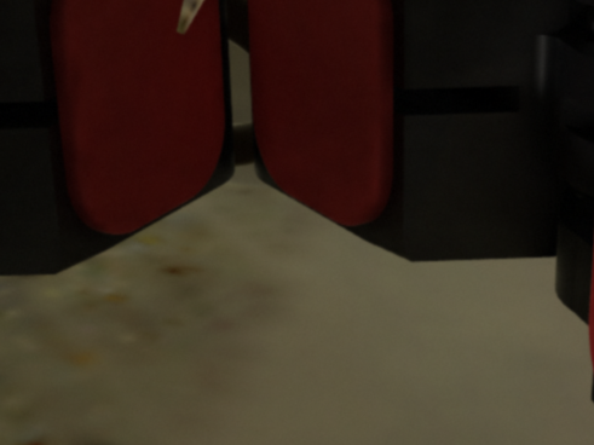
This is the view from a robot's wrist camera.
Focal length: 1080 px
Query: How far from the camera would you say the spot at pixel (206, 383) is (millimetres)? Leave out the unit.
Result: 148
Query: Depth estimate for the spot at pixel (421, 359), please. I need it in millimetres. Leave out the unit.
Result: 152
Query: The spot at pixel (165, 246) — depth (millimetres)? Leave out the unit.
Result: 184
Query: Of the two, the spot at pixel (287, 115) and the spot at pixel (229, 253), which one is farther back?
Result: spot at pixel (229, 253)
Query: Distance of the spot at pixel (84, 142) relative to the spot at pixel (206, 383) (millimetres)? Leave out the unit.
Result: 44
Query: If you measured straight from the spot at pixel (421, 359) to the spot at pixel (165, 246) with a ruler, what would you get (millimetres)? Leave out the unit.
Result: 53
Query: What's the distance from my viewpoint to the spot at pixel (110, 133) (millimetres)? Leave out the unit.
Result: 123
Query: Depth to the spot at pixel (84, 142), please. I need it in millimetres. Leave out the unit.
Result: 119
